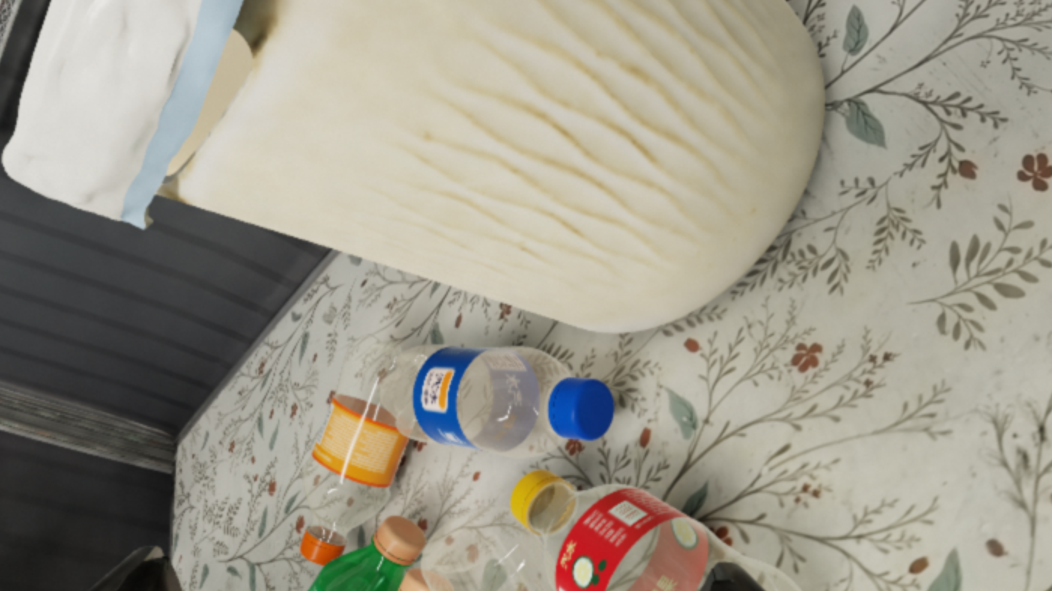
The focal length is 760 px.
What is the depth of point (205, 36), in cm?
17.5
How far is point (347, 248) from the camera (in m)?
0.312
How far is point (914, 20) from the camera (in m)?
0.292
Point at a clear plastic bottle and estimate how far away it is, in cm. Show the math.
Location: (358, 427)
Edges: (324, 541), (398, 344)
Span in the image = √((398 - 324)² + (541 - 344)²) = 210 px
Physical span ≈ 14.4 cm
Depth = focal length · physical span / span in the image = 760 · 14.4 / 210 = 52.1 cm
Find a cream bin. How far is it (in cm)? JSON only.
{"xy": [567, 83], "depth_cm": 23.6}
